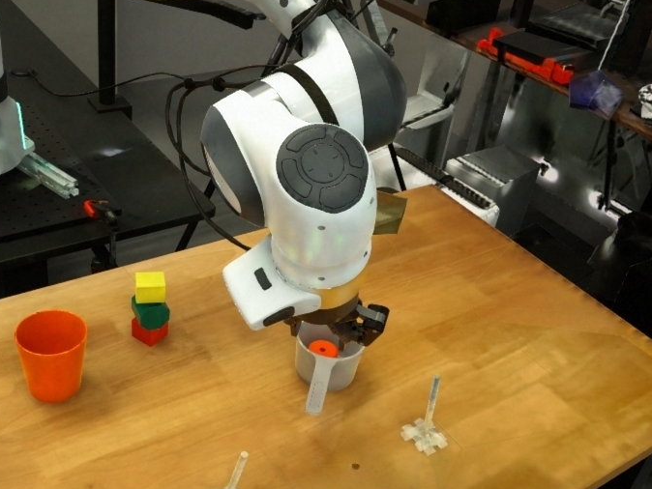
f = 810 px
Distance of the spot at (234,247) relative to the spot at (251,251), in centimeters? No need to be exact. Reply in plain English.
approx 49 centimetres
Compare the depth of the spot at (211,258) and the green octagonal block located at (146,318). Which is farther? Reply in plain English.
Looks like the spot at (211,258).
Compute the depth difference, the spot at (392,55) minus the orange cup located at (46,336). (in centimeters) No need to be exact. Reply in plain English.
Roughly 25 centimetres.
